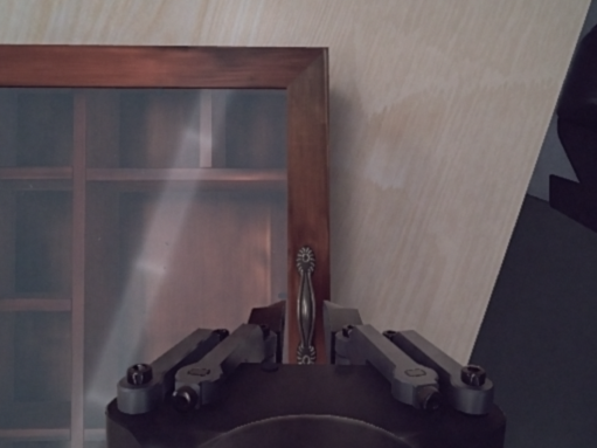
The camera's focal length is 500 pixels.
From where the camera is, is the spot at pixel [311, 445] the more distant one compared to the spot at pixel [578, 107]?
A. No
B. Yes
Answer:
A
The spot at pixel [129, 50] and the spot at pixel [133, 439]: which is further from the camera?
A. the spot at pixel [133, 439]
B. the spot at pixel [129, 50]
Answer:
B
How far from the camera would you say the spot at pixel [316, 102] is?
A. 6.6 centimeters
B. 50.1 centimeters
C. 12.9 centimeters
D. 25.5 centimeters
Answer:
D
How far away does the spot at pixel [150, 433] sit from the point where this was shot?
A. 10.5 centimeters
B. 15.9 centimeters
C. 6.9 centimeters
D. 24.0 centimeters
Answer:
A
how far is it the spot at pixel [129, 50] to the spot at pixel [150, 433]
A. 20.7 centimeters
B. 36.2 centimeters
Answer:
A
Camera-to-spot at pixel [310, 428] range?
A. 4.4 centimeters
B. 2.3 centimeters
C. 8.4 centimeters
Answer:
C
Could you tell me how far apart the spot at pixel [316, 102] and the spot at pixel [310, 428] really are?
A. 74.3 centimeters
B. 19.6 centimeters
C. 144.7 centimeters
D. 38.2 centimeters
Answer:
B
